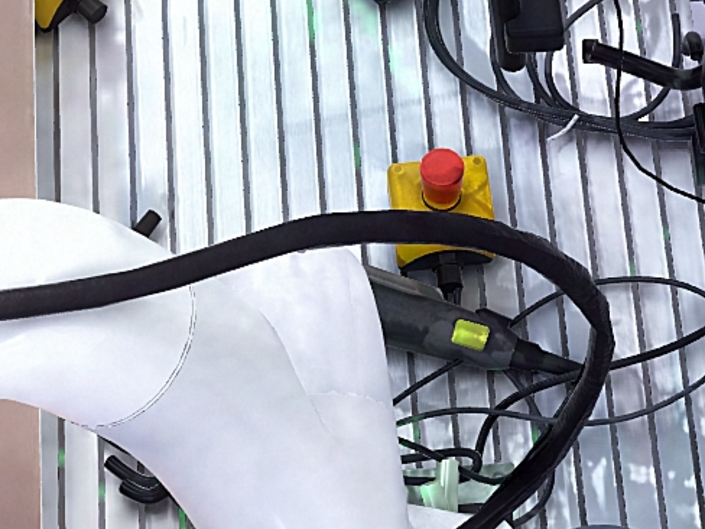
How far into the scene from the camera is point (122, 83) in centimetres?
220.7

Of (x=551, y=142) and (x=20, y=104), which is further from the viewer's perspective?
(x=551, y=142)

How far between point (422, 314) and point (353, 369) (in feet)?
1.426

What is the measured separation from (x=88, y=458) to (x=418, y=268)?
0.973 ft

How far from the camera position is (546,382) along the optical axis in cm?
204.6

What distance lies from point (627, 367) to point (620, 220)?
0.427ft

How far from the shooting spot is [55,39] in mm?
2234

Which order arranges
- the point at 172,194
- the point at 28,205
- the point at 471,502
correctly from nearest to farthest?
the point at 28,205 < the point at 471,502 < the point at 172,194

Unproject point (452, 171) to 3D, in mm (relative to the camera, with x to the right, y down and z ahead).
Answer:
(76, -71, 2044)

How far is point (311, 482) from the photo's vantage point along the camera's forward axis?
1.554 metres

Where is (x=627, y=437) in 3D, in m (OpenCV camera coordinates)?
(0.209, 0.131, 2.048)

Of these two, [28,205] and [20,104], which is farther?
[20,104]

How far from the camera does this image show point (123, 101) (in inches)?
86.56

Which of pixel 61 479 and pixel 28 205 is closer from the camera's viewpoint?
pixel 28 205

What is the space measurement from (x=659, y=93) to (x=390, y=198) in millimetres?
247

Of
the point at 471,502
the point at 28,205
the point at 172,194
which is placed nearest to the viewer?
the point at 28,205

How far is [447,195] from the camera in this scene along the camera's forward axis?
2056mm

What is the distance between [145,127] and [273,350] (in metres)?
0.674

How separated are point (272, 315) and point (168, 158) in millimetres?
562

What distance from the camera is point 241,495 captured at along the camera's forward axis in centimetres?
154.7

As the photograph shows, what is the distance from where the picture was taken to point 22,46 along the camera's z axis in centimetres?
206.1

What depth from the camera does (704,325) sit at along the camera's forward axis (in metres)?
2.091

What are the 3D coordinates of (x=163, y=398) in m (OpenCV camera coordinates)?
(-0.103, 0.073, 1.479)
